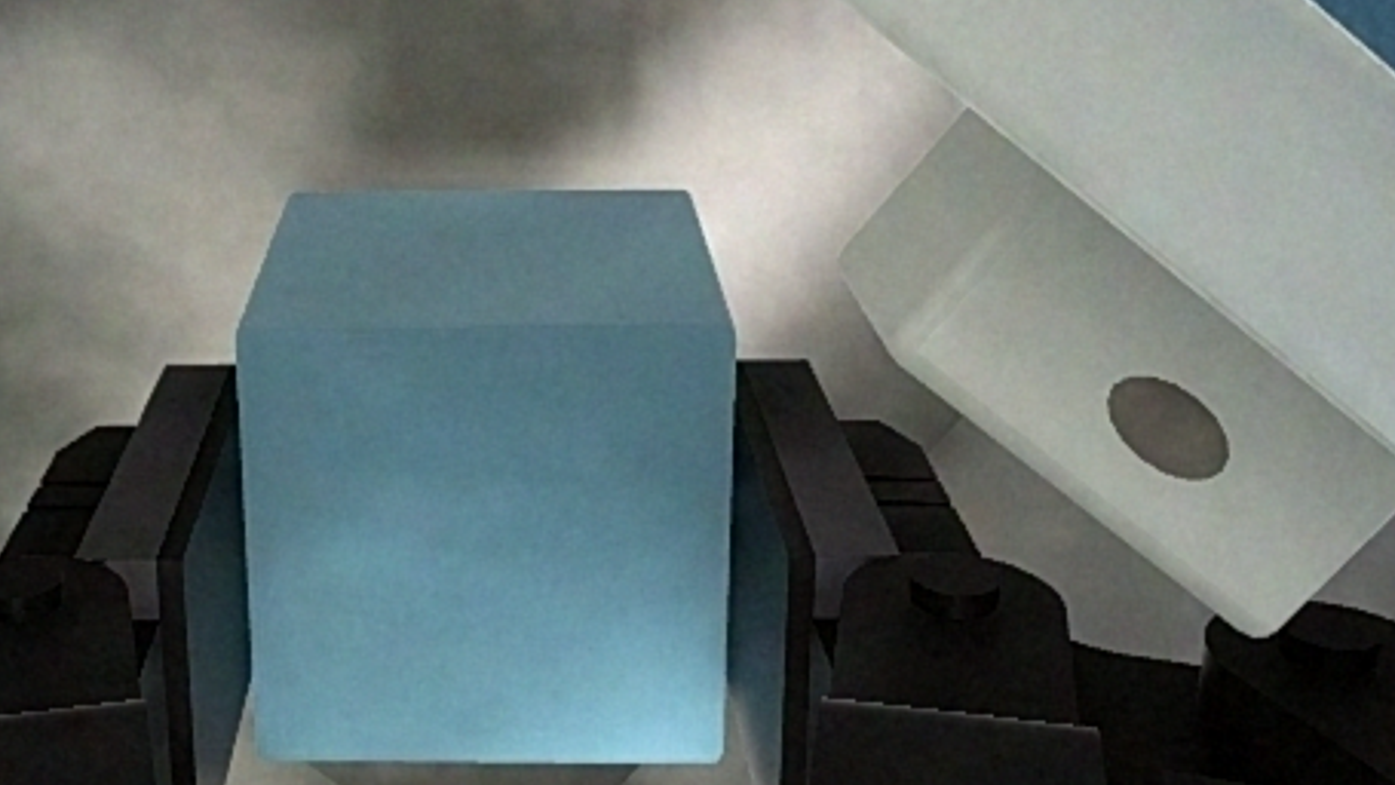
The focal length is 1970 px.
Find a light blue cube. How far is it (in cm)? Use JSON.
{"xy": [580, 366], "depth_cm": 13.9}
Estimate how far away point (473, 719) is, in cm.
14.8
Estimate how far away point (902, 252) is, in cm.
8.7
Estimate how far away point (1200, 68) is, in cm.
7.0
